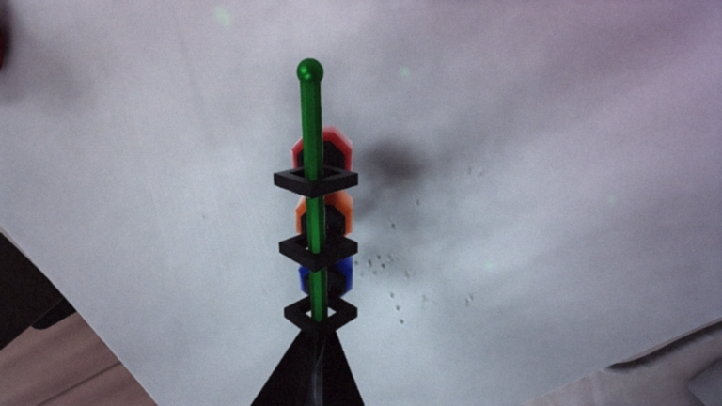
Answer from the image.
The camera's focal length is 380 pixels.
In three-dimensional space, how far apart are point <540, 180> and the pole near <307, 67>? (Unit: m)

Around 0.099 meters.

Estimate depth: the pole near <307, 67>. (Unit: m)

The depth is 0.073 meters.

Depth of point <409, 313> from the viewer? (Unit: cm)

15.5 centimeters from the camera.

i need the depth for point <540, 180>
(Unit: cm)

Depth: 13.6 centimeters.

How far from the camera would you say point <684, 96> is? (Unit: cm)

Point <684, 96> sits about 12.7 centimeters away.

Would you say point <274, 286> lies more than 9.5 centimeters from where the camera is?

yes

